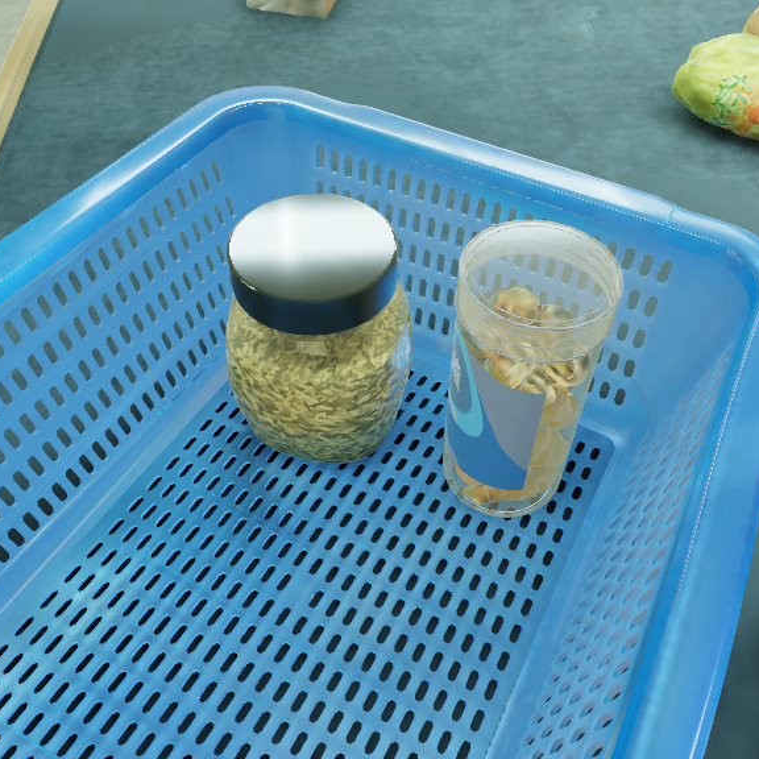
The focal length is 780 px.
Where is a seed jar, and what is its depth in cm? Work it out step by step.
Pixel: (361, 378)
Endpoints: (229, 382), (410, 368)
Span in pixels = sqrt((410 - 229)^2 + (382 - 368)^2) = 182 px
Physical span ≈ 7.5 cm
Depth = focal length * physical span / span in pixels = 780 * 7.5 / 182 = 32.1 cm
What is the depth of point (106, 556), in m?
0.311
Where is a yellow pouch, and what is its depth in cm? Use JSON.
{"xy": [758, 82], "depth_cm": 51.6}
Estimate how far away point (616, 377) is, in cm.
35.2
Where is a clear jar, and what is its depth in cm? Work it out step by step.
Pixel: (501, 447)
Endpoints: (448, 397), (577, 424)
Span in pixels = sqrt((577 - 448)^2 + (424 - 397)^2) = 132 px
Physical span ≈ 5.0 cm
Depth = focal length * physical span / span in pixels = 780 * 5.0 / 132 = 29.5 cm
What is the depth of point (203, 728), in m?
0.275
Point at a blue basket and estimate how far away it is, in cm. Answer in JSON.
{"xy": [660, 473], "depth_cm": 29.5}
